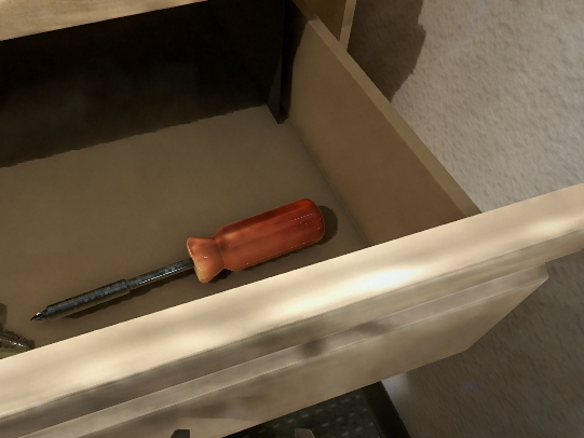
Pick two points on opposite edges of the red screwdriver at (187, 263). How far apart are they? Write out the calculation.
Actual size: about 18.7 cm
Edges: (31, 318), (322, 216)
Apparent size = sqrt((322 - 31)^2 + (318 - 216)^2) = 308 px
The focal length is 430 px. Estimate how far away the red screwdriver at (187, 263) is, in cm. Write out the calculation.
Distance from the camera = focal length * actual size / apparent size = 430 * 18.7 / 308 = 26.1 cm
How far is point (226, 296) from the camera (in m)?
0.148
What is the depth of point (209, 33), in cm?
44.5
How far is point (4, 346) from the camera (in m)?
0.261
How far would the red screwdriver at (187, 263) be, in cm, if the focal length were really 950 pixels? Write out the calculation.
Distance from the camera = focal length * actual size / apparent size = 950 * 18.7 / 308 = 57.7 cm
